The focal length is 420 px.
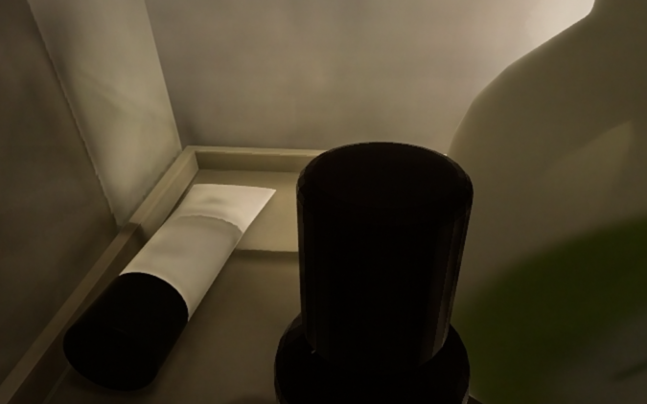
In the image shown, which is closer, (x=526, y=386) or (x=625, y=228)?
(x=625, y=228)

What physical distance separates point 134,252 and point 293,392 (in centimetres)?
11.6

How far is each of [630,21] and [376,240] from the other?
59 mm

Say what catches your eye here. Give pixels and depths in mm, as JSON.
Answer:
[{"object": "white tube", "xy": [179, 256], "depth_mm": 129}]

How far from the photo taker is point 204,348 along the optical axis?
12.4 centimetres

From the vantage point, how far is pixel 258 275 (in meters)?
0.149

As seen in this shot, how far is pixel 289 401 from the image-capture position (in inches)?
2.34

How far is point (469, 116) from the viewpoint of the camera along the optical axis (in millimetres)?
87

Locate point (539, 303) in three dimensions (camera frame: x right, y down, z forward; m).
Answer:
(0.041, 0.019, 0.077)

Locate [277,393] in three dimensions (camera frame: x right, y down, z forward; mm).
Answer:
(-7, 30, 63)

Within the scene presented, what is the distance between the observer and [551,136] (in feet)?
0.227

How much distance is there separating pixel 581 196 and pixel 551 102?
0.054ft

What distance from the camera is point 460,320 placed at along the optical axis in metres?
0.093

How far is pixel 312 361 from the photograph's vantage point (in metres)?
0.059

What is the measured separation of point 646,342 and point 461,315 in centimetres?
3.4

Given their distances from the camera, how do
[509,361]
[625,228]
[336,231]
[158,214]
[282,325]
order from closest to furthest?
[336,231], [625,228], [509,361], [282,325], [158,214]

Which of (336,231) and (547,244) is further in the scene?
(547,244)

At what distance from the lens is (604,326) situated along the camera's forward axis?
7.3 centimetres
